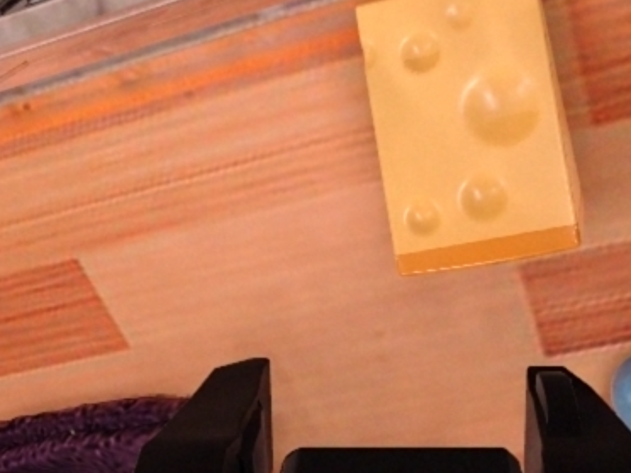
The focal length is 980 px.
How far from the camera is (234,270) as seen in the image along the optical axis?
25.5 cm

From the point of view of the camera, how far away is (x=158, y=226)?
0.826ft

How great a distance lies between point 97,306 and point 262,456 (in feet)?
0.381

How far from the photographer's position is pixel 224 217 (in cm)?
24.7

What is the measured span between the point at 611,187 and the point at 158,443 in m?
0.123

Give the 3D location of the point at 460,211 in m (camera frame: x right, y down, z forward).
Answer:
(0.030, -0.005, 0.200)

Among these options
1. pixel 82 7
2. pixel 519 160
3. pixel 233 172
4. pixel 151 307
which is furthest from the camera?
pixel 82 7

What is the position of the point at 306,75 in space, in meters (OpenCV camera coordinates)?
(-0.002, -0.036, 0.222)

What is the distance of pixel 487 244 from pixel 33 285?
132mm

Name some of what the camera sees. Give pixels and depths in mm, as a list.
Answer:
- yellow toy [484, 60]: 199 mm

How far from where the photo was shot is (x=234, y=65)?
22.4 centimetres

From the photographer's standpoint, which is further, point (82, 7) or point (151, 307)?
point (82, 7)

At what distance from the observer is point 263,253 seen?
25.0 centimetres

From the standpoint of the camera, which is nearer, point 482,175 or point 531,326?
point 482,175

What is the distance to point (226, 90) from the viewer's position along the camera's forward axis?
0.228 metres

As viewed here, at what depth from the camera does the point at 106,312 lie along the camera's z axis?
0.270 m

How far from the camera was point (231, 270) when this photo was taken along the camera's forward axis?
0.837 feet

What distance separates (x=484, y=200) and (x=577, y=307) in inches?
2.28
